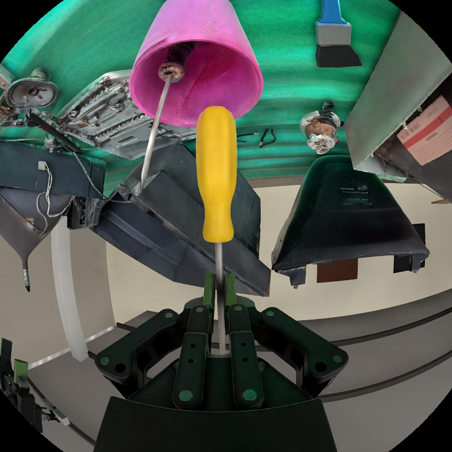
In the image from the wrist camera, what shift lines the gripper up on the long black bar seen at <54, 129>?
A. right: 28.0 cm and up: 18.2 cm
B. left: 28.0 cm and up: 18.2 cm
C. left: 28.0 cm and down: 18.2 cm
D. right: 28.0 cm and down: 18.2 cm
B.
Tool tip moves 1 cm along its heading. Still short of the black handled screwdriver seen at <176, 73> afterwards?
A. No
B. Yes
B.
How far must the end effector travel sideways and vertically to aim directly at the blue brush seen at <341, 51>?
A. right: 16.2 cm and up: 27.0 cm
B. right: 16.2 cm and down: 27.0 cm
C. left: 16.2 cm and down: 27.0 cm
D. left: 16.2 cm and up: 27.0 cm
A.
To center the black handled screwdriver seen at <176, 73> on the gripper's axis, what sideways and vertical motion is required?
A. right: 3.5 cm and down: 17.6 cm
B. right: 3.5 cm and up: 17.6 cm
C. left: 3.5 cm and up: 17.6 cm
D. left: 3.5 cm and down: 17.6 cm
C.
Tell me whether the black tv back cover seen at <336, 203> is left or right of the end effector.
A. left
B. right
B.
